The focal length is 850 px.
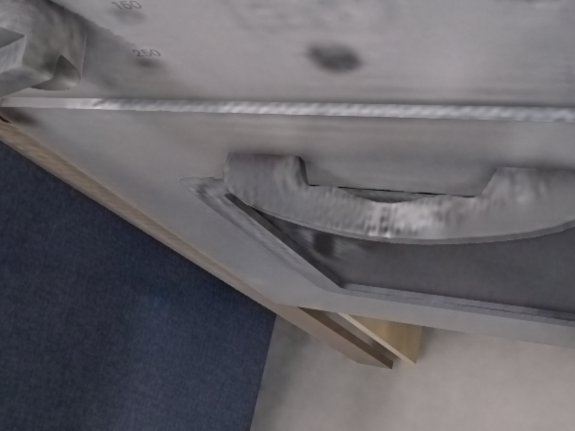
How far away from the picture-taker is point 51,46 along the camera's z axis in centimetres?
23.1

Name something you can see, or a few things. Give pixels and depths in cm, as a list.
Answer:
- gray stove knob (23, 49): 22.6 cm

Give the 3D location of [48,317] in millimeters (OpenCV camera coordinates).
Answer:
(-170, 72, 597)

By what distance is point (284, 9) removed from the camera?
21.2 cm

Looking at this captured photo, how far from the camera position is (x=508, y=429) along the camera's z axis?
2.470 ft

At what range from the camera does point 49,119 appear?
12.73 inches

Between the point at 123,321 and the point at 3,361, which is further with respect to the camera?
the point at 123,321

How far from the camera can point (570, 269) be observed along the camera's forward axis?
0.369m

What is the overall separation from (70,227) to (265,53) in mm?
405

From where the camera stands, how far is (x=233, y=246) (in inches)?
18.04

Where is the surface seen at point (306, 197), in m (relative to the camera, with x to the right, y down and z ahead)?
(0.007, -0.006, 0.293)

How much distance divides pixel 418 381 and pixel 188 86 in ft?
1.903

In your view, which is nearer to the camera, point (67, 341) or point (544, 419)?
point (67, 341)

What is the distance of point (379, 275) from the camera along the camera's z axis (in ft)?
1.508

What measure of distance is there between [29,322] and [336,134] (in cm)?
37.9

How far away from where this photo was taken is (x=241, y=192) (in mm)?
304

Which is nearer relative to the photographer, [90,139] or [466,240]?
[466,240]

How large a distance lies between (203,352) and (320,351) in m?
0.135
